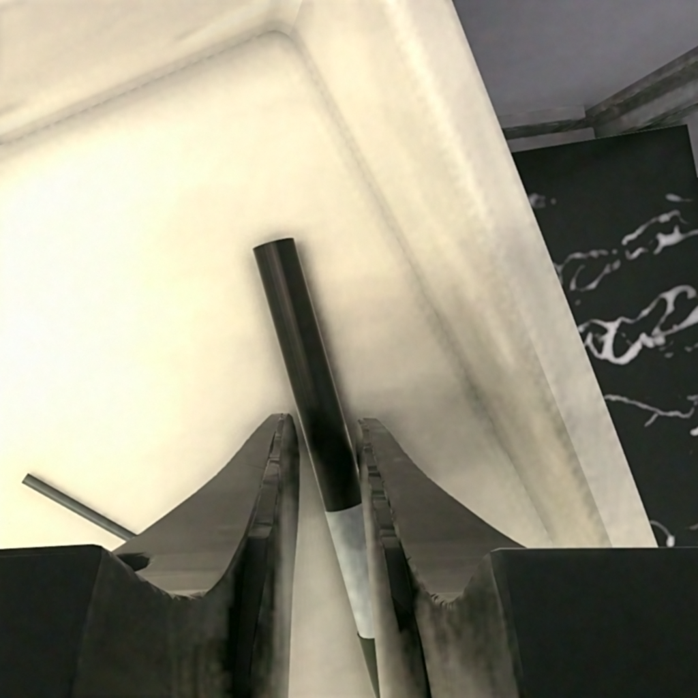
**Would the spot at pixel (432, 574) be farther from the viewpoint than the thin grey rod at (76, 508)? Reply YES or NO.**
NO

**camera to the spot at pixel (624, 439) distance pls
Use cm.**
44

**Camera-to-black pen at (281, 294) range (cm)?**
15

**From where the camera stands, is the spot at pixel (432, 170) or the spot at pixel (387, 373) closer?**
spot at pixel (432, 170)

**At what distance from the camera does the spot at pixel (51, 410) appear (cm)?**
15

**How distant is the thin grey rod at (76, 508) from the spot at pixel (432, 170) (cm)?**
9

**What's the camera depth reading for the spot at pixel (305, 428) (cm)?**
15

